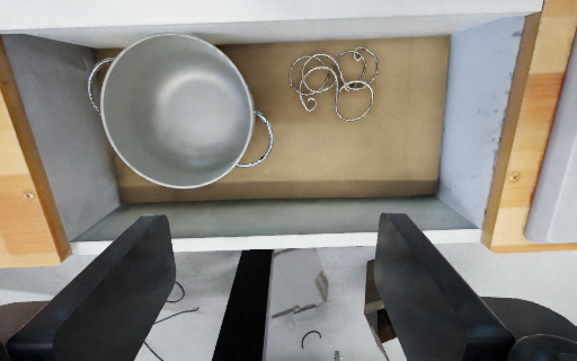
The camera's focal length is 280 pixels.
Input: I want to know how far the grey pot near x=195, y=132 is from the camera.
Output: 11.0 inches.
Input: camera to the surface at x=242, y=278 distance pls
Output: 24.1 inches.
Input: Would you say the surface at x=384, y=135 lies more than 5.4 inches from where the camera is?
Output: Yes.
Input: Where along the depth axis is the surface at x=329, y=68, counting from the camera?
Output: 10.0 inches.
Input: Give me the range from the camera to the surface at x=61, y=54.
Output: 8.8 inches.
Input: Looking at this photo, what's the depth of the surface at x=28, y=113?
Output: 7.6 inches.
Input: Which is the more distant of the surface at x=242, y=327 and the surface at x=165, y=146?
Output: The surface at x=242, y=327.
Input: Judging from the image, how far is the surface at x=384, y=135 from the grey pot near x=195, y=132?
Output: 7.3 inches.
